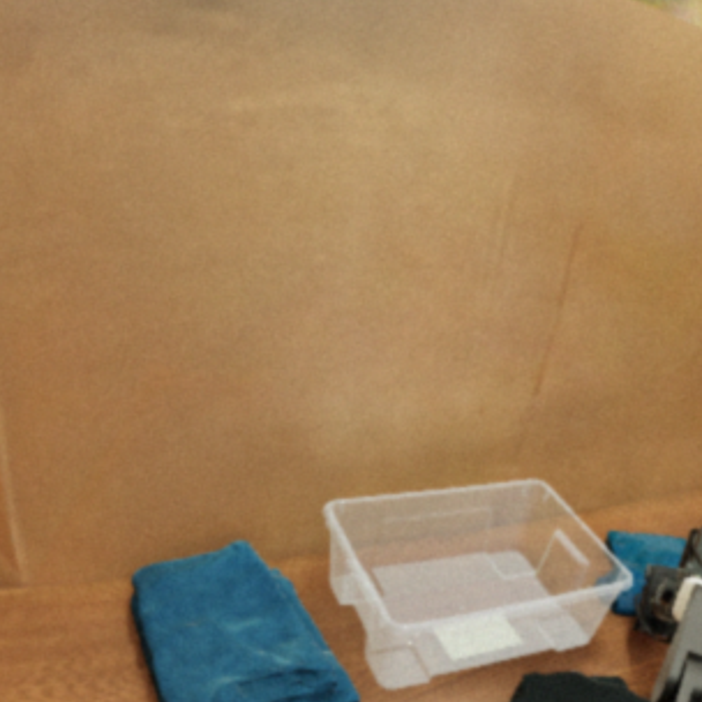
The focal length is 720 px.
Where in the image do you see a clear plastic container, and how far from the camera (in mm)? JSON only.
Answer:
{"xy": [486, 585], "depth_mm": 1077}

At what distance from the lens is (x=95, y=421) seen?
0.89 m

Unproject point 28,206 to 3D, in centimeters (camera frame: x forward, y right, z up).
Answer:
(75.0, -36.1, 16.7)

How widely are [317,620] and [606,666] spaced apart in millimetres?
432

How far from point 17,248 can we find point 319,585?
645 millimetres

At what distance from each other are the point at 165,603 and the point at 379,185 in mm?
605

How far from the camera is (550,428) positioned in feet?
3.90

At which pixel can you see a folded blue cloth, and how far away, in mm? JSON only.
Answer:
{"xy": [245, 622], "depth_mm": 890}

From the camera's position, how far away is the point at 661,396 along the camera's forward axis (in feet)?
4.17

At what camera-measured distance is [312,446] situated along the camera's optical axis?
1.03 m

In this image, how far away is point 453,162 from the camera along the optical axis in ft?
3.02

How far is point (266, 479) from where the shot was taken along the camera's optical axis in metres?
1.02

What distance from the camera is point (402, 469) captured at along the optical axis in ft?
3.63

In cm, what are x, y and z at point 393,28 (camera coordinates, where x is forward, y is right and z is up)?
(81.4, 4.7, 38.9)

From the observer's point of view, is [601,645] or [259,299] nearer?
[259,299]

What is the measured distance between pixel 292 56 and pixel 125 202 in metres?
0.25

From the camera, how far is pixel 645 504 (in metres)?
1.37
